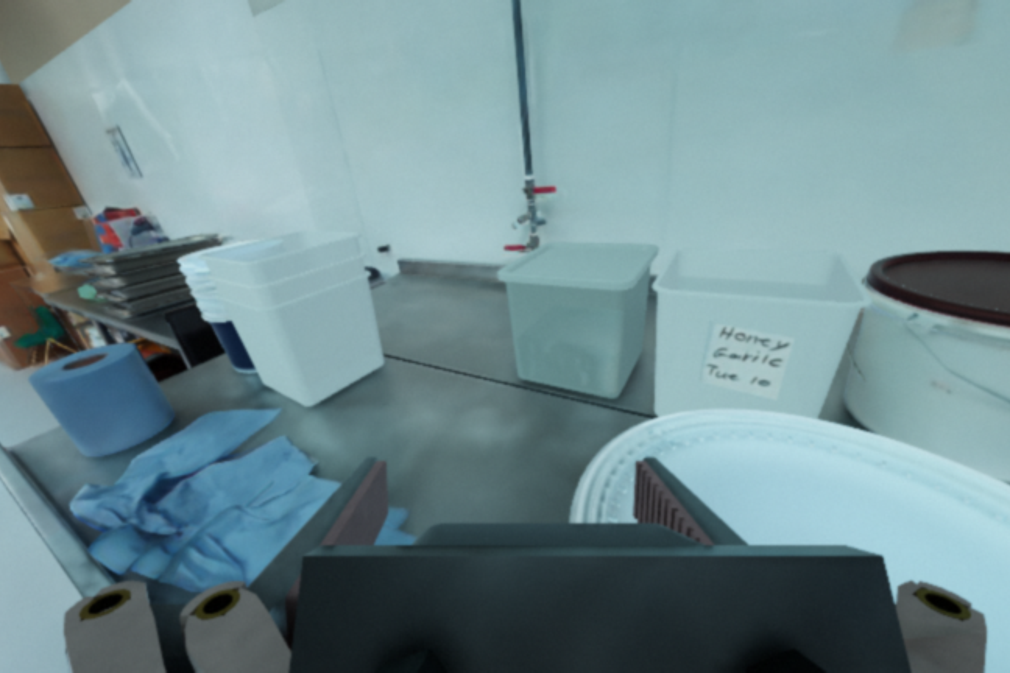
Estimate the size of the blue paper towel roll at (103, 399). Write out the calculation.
Real size ≈ 21.5 cm
Opposite edges: (76, 352), (130, 447)
Size in pixels = √((130 - 76)² + (447 - 352)²) = 109 px
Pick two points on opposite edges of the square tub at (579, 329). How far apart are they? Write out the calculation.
Real size ≈ 26.5 cm
Opposite edges: (514, 345), (643, 330)
Size in pixels = √((643 - 514)² + (345 - 330)²) = 130 px
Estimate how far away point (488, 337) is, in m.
1.011
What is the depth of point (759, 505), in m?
0.242
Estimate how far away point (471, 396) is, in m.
0.775
